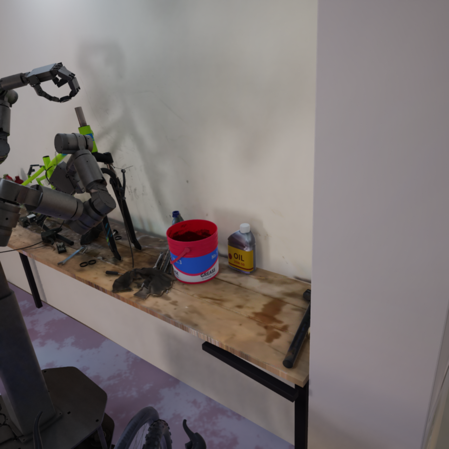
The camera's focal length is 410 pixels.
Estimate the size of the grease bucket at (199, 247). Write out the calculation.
Real size ≈ 27.0 cm
Edge pixels: (190, 219), (195, 284)
Apparent size = √((195 − 190)² + (284 − 219)²) = 65 px
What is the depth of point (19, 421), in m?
1.650
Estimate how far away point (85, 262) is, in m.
1.823
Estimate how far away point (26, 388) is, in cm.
163.2
